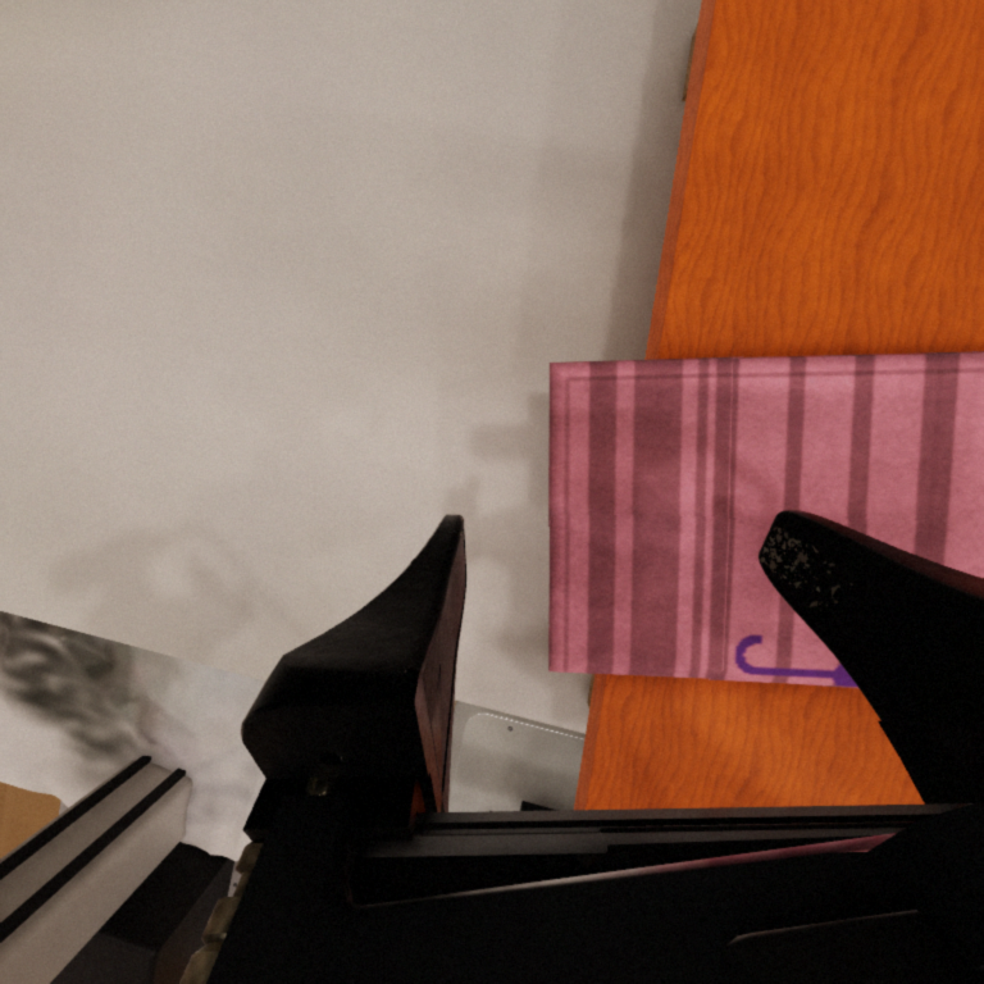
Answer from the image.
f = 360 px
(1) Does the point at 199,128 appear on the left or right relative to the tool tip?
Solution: left
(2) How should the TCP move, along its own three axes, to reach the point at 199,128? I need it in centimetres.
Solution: left: 25.9 cm / up: 17.8 cm / forward: 27.3 cm
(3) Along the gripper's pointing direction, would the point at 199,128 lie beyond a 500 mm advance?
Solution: no
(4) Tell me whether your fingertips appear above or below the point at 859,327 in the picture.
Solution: below
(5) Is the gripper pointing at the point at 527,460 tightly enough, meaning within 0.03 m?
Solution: no
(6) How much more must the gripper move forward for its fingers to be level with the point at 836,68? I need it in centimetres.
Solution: 11.5 cm
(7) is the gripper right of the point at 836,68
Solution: no
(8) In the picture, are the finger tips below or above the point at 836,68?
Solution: below
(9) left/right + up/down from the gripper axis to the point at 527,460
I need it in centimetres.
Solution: left: 1.4 cm / down: 3.8 cm
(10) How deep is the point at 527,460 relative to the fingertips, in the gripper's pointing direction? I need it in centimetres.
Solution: 14.5 cm
